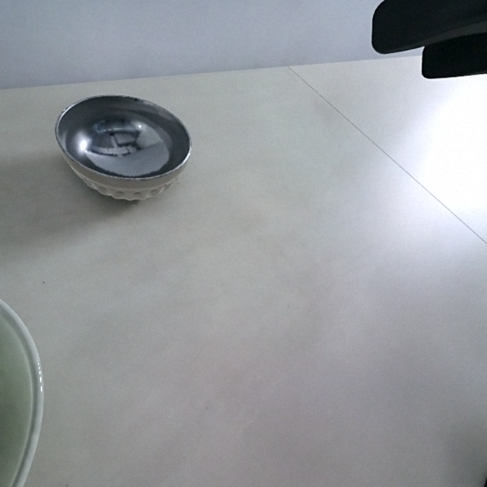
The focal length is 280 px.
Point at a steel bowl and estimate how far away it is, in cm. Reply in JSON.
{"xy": [135, 163], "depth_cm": 36.8}
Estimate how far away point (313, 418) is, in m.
0.272
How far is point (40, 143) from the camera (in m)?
0.351
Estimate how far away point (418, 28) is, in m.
0.130
